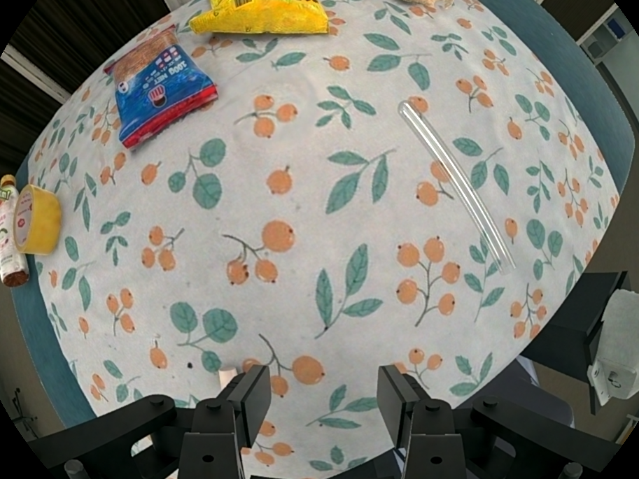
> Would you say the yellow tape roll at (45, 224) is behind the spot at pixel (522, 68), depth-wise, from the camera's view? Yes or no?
No.
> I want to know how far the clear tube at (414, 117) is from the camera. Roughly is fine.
21 centimeters.
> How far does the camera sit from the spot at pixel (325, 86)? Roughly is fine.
23 centimeters.
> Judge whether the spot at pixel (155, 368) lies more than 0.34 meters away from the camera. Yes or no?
No.
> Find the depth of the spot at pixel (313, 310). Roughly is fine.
21 centimeters.
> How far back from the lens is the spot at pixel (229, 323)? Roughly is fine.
21 centimeters.
